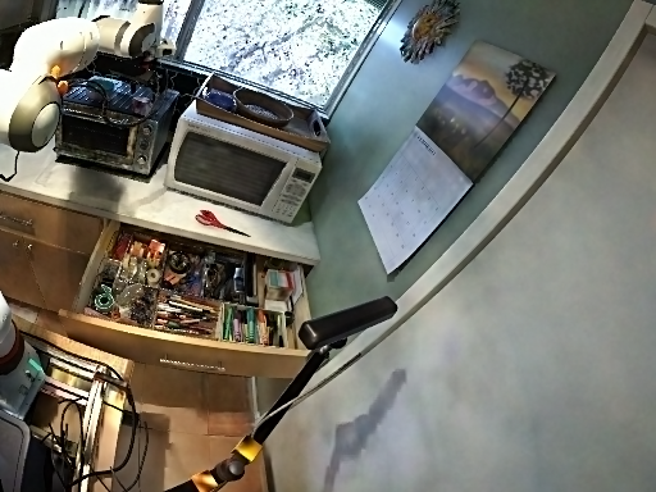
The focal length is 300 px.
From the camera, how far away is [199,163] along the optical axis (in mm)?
931

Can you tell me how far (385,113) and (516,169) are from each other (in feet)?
1.948

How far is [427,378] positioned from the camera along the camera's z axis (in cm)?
59.1

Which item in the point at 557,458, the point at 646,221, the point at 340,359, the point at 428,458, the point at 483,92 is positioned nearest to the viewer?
the point at 646,221

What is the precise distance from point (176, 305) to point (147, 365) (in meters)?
0.774

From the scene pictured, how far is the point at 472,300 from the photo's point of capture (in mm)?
544

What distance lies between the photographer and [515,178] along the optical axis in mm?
474

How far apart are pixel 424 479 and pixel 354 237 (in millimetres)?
731

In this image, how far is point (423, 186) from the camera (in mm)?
705

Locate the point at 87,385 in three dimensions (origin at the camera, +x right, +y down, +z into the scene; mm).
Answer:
(-639, 370, 558)

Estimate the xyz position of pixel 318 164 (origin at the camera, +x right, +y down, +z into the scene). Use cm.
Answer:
(-3.3, -28.3, 102.0)

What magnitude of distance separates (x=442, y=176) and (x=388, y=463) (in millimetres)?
714

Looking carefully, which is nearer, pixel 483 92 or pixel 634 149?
pixel 634 149

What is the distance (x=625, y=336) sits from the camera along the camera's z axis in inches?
10.35

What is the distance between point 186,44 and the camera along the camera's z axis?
103.6 cm

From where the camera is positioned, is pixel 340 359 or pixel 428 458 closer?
pixel 428 458

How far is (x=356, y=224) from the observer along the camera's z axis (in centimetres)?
97.6
